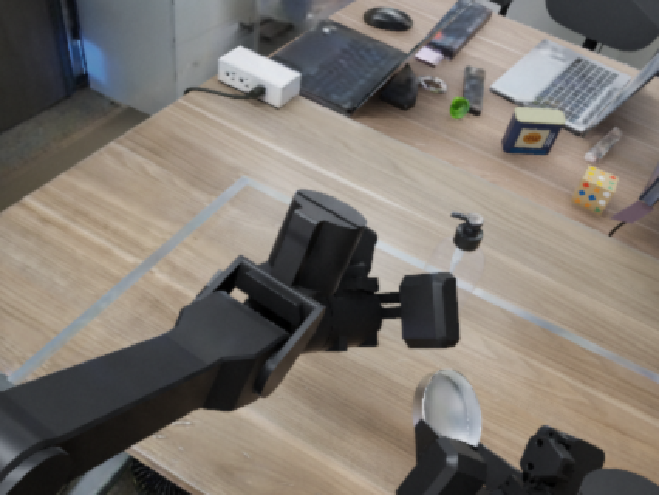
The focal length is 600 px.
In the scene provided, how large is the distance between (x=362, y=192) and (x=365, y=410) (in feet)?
1.337

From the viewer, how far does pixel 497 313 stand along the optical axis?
86.7 centimetres

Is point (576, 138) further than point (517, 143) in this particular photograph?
Yes

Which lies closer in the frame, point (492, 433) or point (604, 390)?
point (492, 433)

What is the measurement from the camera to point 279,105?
3.700ft

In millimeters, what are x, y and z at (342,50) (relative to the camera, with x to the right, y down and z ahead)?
(29, -435, 1370)

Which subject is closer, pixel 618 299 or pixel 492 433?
pixel 492 433

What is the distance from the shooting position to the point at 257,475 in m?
0.645

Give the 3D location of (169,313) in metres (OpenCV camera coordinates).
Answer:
(-0.207, 0.086, 0.779)

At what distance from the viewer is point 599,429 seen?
2.475 ft

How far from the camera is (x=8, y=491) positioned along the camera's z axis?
0.727ft

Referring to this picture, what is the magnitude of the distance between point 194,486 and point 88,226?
16.44 inches

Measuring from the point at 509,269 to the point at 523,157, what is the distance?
0.379 meters

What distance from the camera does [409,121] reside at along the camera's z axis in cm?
124.9

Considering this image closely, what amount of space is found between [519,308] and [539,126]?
0.464 meters

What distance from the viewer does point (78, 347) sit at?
723 millimetres

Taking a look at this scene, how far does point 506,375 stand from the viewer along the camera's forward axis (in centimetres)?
79.2
